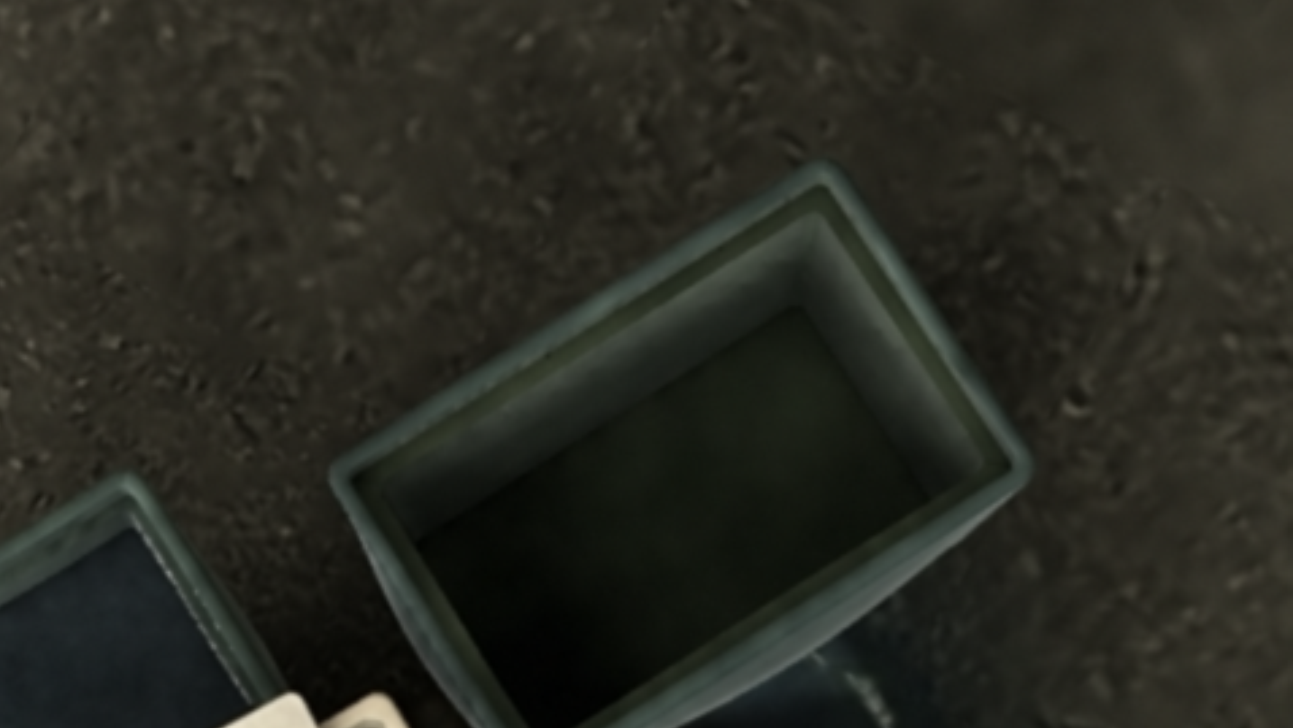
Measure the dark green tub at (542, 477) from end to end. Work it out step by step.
Actual span: about 63.8 cm
Edge pixels: (416, 654), (943, 319)
Span in the image = sqrt((943 - 416)^2 + (654 - 319)^2) = 624 px
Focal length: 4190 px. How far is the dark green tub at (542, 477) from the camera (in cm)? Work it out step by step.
Depth = focal length * actual span / span in the image = 4190 * 63.8 / 624 = 428.4 cm
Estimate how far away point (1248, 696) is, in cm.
463.5
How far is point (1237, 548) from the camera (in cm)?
465.9
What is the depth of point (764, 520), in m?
4.66
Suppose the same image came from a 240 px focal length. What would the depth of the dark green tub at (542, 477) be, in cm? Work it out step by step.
Depth = focal length * actual span / span in the image = 240 * 63.8 / 624 = 24.5 cm
